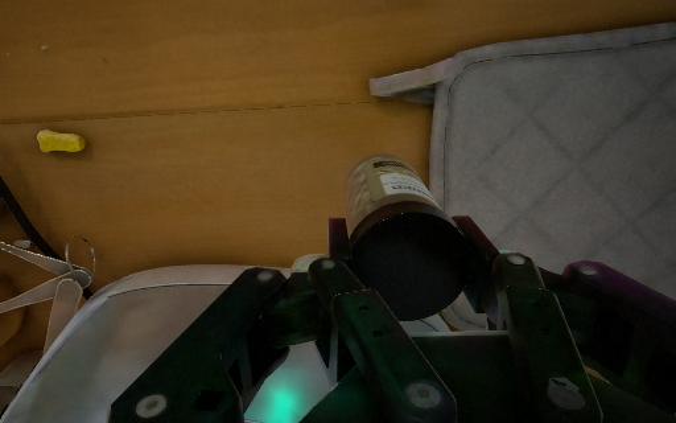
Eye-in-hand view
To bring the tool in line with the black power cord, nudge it left.
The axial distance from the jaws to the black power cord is 11.3 centimetres.
